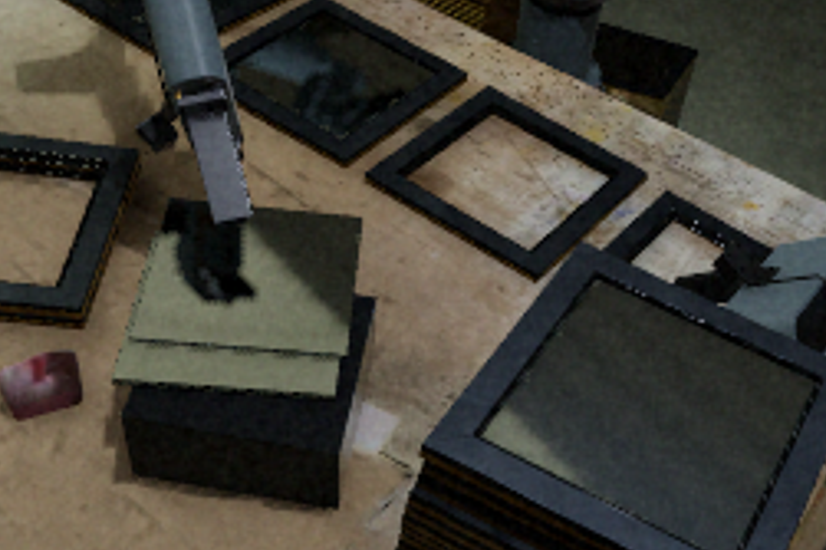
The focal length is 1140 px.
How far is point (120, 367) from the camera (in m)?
0.84
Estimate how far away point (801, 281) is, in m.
0.90
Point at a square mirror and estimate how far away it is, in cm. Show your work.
Location: (291, 265)
Opposite edges: (148, 268), (354, 289)
Apparent size = √((354 - 148)² + (289 - 268)²) = 207 px
Actual size ≈ 16.1 cm
Distance = focal length · actual size / apparent size = 1140 · 16.1 / 207 = 88.7 cm
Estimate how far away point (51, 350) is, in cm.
93.4
